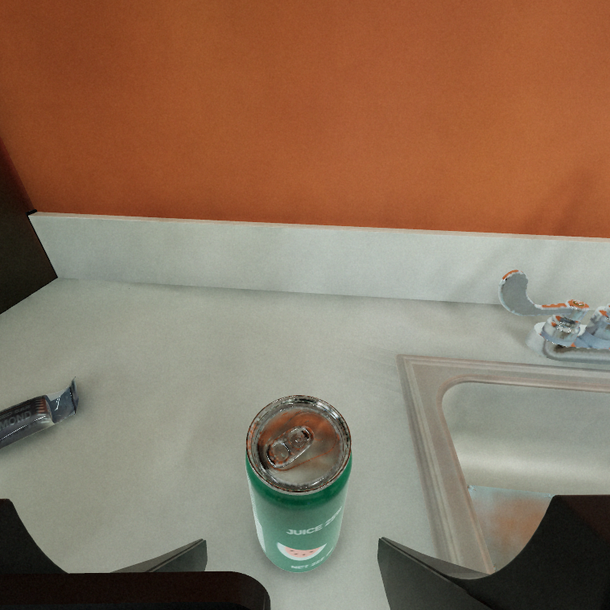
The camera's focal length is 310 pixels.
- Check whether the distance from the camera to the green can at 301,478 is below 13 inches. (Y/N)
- Y
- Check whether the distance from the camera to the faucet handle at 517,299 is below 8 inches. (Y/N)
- N
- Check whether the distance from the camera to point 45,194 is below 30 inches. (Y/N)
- Y
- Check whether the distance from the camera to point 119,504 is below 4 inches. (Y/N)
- N
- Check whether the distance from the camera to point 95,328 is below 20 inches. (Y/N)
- Y
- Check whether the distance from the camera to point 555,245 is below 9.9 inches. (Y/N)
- N
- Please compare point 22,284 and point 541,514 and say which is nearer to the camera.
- point 541,514
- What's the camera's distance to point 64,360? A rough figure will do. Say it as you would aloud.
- fourteen inches
